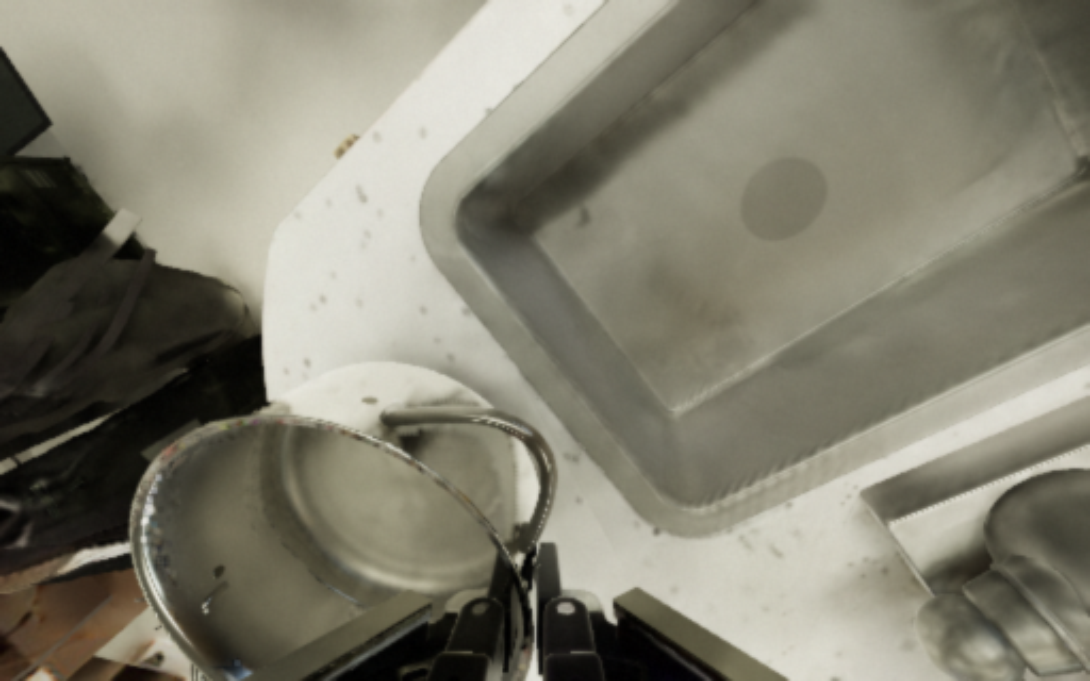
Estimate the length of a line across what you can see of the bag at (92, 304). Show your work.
True size ≈ 20.5 cm
Edges: (72, 257), (131, 392)
Apparent size = √((131 − 72)² + (392 − 257)²) = 147 px
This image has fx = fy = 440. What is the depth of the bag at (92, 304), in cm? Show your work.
Depth = focal length × true size ÷ apparent size = 440 × 20.5 ÷ 147 = 61.4 cm
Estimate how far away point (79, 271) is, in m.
0.589
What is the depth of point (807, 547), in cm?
18.5
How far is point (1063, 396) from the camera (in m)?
0.151
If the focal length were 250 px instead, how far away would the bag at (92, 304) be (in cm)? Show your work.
Depth = focal length × true size ÷ apparent size = 250 × 20.5 ÷ 147 = 34.9 cm
